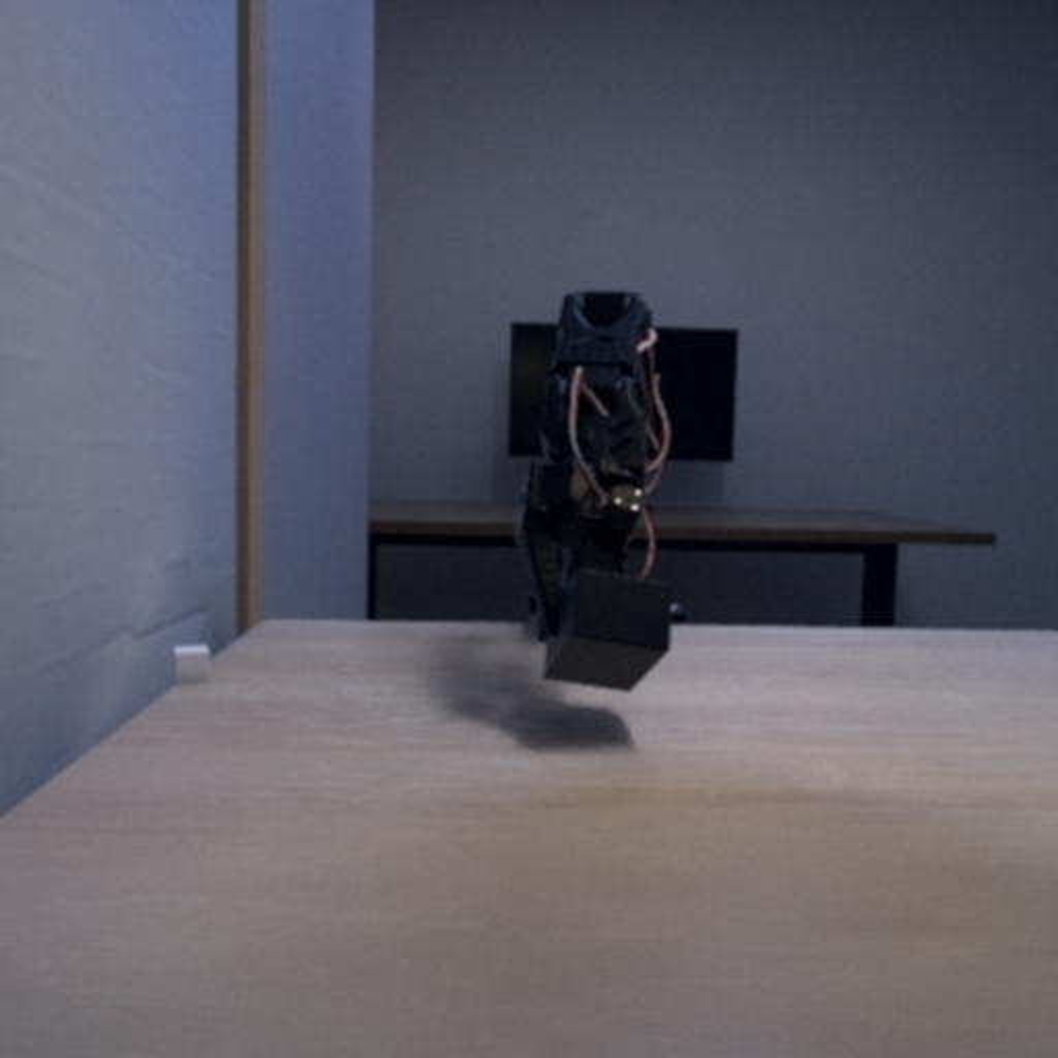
Query: Can the hand, opened 10 centimetres, get around the black box? True or false?
Result: True.
Query: Does the white block or the black box sit farther from the camera?
Result: The white block.
